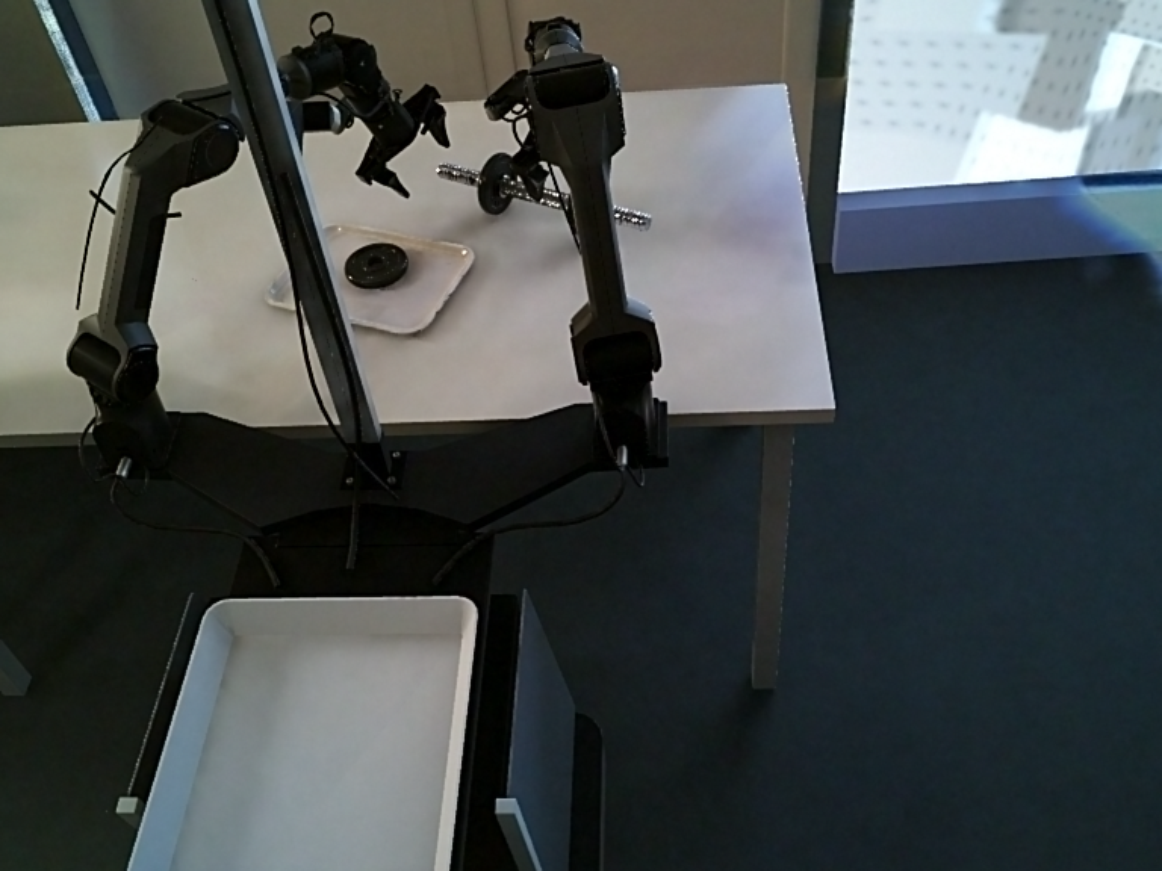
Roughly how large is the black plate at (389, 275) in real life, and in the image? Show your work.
True span: about 9.3 cm
Edge pixels: (344, 265), (408, 265)
Span in pixels = 408 - 344 = 64 px
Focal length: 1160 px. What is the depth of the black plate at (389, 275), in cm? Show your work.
Depth = focal length * true span / span in pixels = 1160 * 9.3 / 64 = 168.6 cm
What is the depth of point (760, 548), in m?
1.731
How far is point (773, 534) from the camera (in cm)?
170.6
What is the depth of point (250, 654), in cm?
126.7
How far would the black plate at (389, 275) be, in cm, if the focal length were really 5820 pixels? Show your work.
Depth = focal length * true span / span in pixels = 5820 * 9.3 / 64 = 845.7 cm
